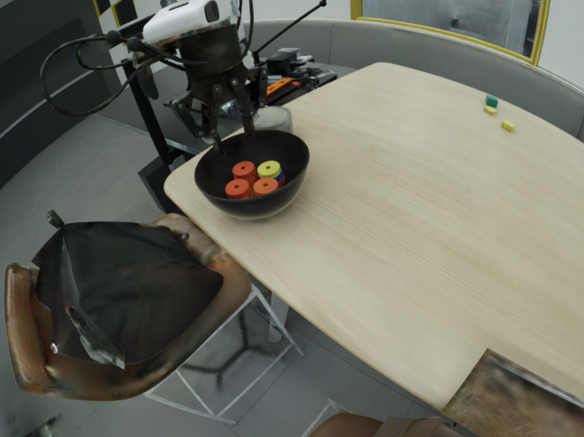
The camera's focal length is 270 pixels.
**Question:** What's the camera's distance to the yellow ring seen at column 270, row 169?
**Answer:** Estimated at 40.5 cm.

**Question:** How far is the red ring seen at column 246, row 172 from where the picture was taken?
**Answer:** The red ring seen at column 246, row 172 sits about 40.8 cm away.

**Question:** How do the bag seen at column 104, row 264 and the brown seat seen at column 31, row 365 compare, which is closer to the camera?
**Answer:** The brown seat, I think.

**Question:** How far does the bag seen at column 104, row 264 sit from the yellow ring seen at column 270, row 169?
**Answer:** My estimate is 41.1 cm.

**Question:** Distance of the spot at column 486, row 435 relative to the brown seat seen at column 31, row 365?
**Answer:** They're about 68.1 cm apart.

